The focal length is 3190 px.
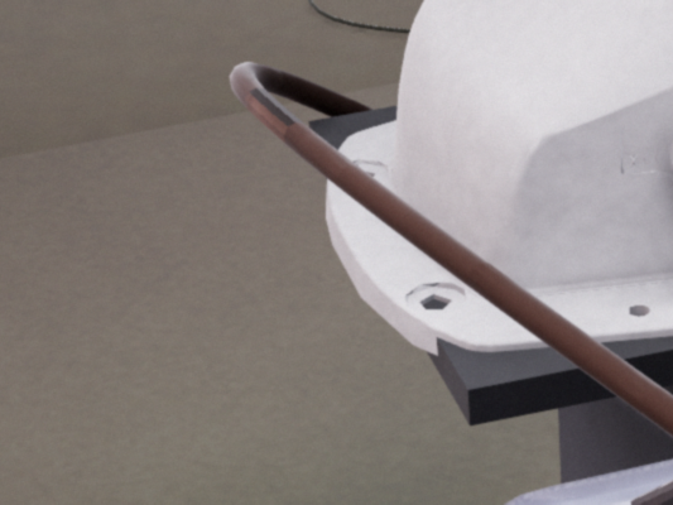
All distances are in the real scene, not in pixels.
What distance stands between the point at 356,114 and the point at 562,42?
0.464 ft

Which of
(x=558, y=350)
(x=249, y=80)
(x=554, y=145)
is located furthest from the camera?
(x=249, y=80)

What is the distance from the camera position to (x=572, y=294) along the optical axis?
877mm

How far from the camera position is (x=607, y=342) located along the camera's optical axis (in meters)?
0.861

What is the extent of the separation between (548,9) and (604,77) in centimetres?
2.9

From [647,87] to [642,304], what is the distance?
6.1cm

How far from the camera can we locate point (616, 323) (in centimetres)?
86.4

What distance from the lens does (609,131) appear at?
2.808ft

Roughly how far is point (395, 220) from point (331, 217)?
0.113 m

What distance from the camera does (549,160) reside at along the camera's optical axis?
33.79 inches

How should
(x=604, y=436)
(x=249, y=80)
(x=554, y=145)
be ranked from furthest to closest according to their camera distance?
1. (x=604, y=436)
2. (x=249, y=80)
3. (x=554, y=145)

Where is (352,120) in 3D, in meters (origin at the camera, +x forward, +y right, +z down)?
(0.988, 0.005, -0.041)

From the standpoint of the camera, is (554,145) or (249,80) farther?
(249,80)

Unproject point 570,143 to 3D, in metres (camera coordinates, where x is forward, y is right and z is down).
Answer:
(0.856, 0.063, -0.029)

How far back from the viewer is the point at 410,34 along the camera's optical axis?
0.927 m

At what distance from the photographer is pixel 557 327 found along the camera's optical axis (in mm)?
761

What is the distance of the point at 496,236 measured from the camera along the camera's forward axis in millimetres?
871

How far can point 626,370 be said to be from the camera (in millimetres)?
741

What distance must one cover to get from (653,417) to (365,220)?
0.686 ft

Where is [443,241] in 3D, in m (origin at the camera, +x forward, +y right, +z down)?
(0.804, 0.027, -0.003)

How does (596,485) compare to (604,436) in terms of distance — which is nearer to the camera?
(596,485)

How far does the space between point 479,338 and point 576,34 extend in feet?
0.283

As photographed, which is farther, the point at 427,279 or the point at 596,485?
the point at 427,279
